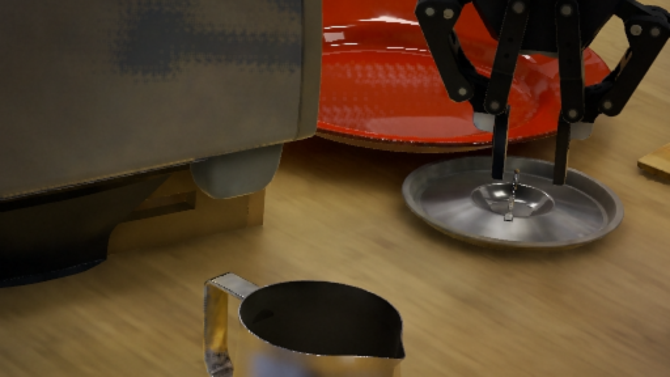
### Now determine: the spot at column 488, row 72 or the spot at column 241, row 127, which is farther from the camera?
The spot at column 488, row 72

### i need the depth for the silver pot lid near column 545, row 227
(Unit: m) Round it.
1.2 meters

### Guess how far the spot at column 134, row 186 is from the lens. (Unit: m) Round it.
1.1 meters

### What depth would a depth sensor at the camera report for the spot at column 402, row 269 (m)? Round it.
1.2 meters

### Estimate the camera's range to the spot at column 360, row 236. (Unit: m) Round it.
1.2 meters

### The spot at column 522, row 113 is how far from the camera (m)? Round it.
1.4 meters

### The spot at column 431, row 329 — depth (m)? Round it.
1.1 meters

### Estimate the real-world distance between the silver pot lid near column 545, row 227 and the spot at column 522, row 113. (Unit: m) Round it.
0.2 meters

